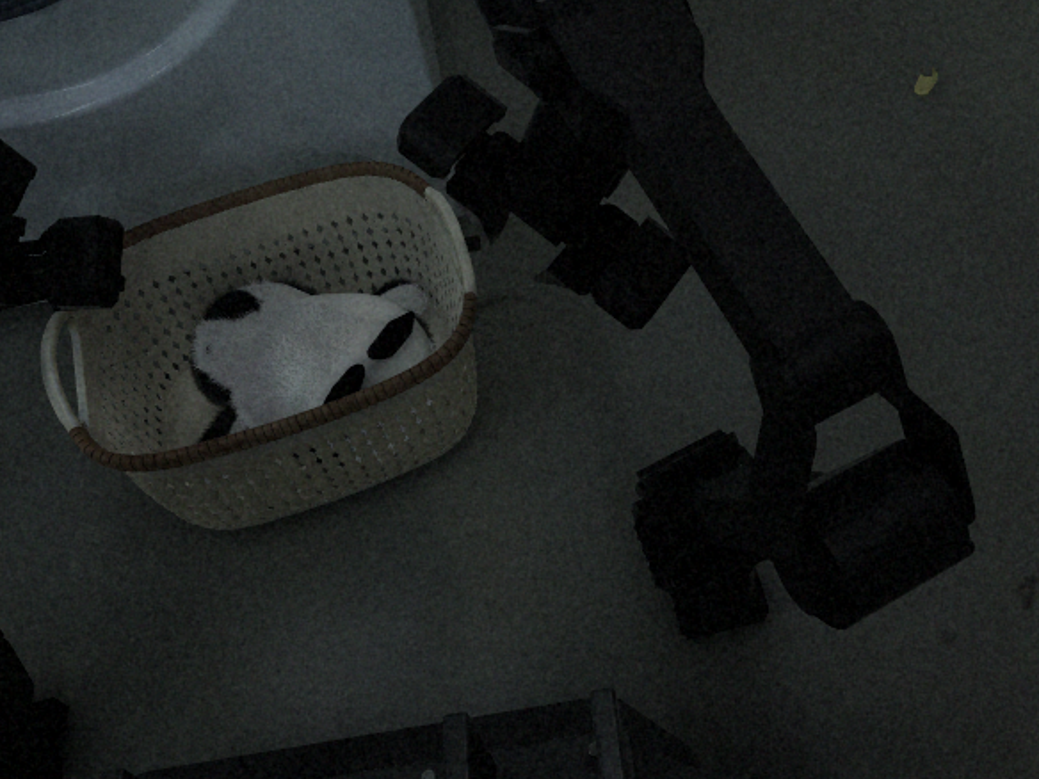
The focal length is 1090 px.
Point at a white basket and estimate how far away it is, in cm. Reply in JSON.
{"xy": [157, 249], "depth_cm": 87.0}
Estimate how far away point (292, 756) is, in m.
0.69
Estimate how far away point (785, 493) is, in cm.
43.5
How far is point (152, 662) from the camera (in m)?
0.80
